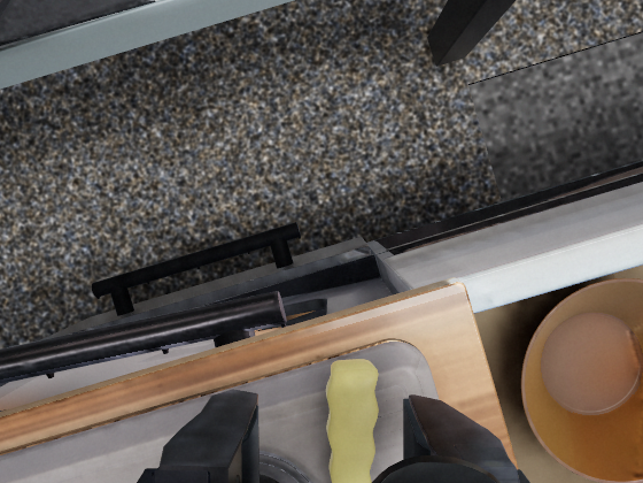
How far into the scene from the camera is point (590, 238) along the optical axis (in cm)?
22.1

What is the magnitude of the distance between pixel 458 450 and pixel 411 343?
0.276 feet

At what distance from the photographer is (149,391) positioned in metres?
0.217

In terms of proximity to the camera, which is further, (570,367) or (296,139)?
(296,139)

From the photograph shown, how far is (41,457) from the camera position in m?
0.211

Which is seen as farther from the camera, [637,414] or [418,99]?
[418,99]

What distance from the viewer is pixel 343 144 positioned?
73.8 centimetres

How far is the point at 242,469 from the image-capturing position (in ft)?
0.446

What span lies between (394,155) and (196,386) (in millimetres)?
554

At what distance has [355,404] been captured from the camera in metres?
0.191

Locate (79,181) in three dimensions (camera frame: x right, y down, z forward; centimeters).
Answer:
(-27.3, -6.8, 74.6)

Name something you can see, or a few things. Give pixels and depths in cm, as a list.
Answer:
- yellow fry (363, 411): 19.1 cm

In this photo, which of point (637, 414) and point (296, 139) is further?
point (296, 139)

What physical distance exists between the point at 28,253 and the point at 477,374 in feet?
2.168

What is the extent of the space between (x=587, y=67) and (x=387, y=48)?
0.726ft

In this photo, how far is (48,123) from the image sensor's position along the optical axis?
743mm

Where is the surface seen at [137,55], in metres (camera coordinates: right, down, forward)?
(-0.206, -0.208, 0.737)

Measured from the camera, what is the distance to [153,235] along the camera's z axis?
74.8cm
